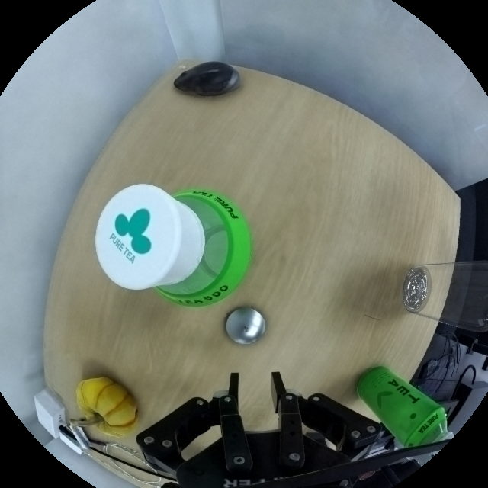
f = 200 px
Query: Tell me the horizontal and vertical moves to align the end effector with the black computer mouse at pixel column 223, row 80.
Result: Left 5 cm and up 41 cm
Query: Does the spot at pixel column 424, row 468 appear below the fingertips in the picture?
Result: Yes
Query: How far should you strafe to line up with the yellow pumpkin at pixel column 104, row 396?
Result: Left 23 cm
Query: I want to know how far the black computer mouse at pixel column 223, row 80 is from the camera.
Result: 25 cm
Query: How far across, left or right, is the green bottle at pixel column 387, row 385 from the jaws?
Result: Right 19 cm
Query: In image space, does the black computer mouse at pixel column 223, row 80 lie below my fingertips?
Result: No
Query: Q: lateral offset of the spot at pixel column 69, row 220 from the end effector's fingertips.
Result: Left 34 cm
